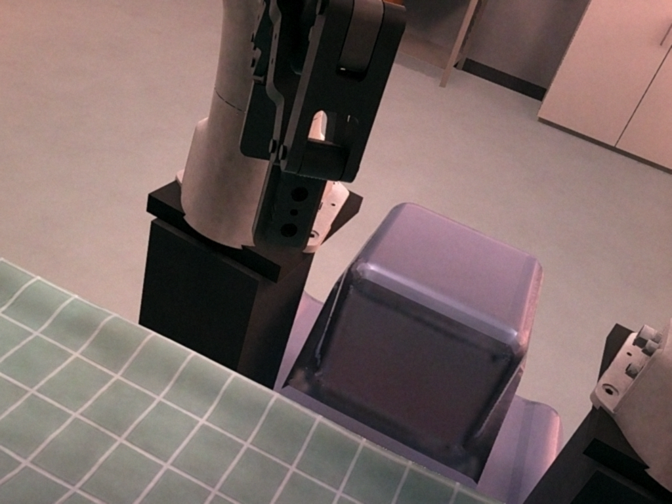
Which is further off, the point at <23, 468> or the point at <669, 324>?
The point at <669, 324> is farther.
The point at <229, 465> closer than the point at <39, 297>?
yes
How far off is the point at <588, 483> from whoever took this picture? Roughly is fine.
About 58 centimeters from the camera.
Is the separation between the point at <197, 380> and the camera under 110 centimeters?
yes
